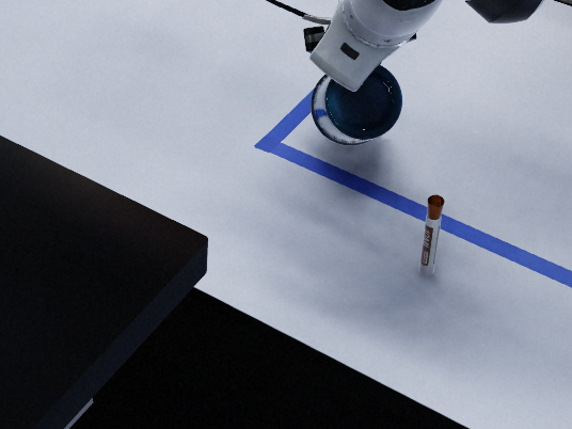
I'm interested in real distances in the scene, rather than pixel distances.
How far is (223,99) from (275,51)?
0.419 ft

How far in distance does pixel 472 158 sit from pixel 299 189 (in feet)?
0.76

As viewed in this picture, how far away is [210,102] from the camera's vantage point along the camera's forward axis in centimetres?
147.6

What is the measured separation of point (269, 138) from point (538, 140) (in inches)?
13.98

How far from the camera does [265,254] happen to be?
1283 millimetres

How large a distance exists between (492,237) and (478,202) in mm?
61

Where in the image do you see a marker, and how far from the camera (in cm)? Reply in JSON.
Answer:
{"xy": [433, 231], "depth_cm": 120.3}

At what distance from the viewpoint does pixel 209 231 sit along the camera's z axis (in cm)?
131.0

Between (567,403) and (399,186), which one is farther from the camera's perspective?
(399,186)

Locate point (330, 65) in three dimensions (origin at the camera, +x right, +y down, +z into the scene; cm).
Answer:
(4.7, -15.8, 115.0)

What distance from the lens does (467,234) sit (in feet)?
4.28

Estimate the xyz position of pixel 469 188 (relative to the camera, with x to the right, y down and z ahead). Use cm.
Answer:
(23.1, -3.3, 136.0)

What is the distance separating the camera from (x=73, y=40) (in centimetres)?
157.3

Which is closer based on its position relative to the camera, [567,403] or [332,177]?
[567,403]

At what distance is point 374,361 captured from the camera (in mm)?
1174

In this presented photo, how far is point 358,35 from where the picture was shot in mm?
1134

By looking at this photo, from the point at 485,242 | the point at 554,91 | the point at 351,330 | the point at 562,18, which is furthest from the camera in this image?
the point at 562,18

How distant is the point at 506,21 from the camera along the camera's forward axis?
109.7cm
